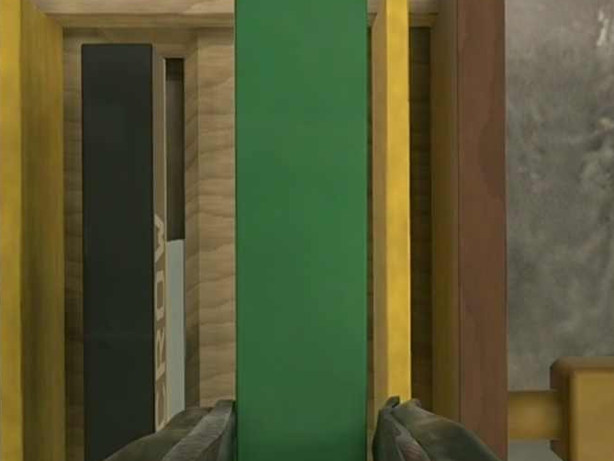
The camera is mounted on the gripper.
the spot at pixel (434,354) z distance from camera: 0.259 metres
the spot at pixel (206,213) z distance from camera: 0.262 metres
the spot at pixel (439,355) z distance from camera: 0.250 metres
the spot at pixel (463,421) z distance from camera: 0.219 metres
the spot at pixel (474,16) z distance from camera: 0.218 metres
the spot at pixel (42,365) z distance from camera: 0.240 metres
